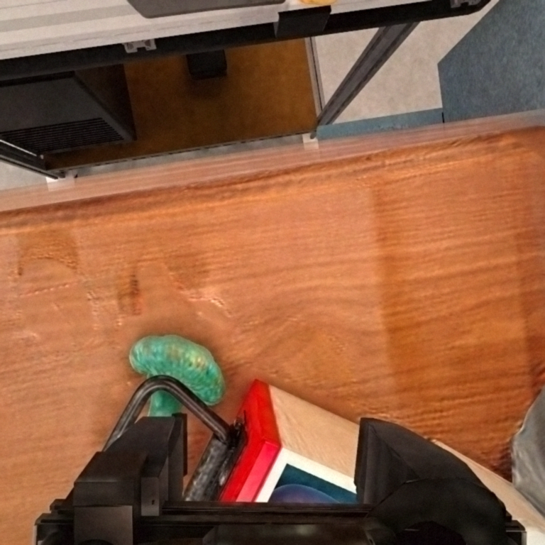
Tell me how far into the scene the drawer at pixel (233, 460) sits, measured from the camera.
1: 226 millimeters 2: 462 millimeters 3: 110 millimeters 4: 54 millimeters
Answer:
1
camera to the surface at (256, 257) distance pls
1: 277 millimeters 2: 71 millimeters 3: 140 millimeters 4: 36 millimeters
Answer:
1
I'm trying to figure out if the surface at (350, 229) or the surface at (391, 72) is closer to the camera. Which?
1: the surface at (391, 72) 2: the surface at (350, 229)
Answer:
2
